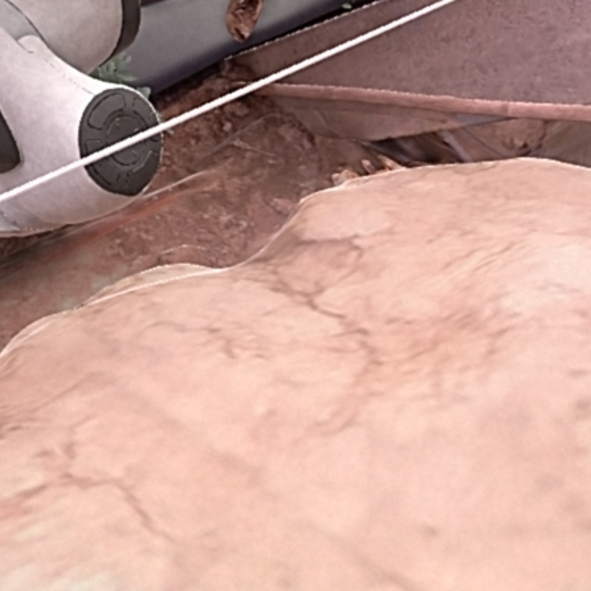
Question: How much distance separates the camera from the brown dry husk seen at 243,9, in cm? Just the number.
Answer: 83.6

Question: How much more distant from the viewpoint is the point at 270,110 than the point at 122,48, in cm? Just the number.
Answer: 31.8

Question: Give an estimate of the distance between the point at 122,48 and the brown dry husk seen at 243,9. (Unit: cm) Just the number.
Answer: 36.8

